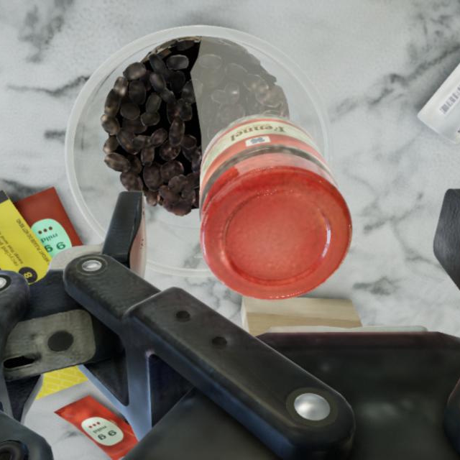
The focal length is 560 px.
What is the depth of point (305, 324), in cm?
35.2
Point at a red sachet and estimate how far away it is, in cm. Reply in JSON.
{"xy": [41, 215], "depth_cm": 34.4}
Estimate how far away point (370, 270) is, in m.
0.38
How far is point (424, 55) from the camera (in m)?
0.31
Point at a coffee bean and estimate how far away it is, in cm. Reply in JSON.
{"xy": [152, 175], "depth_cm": 24.2}
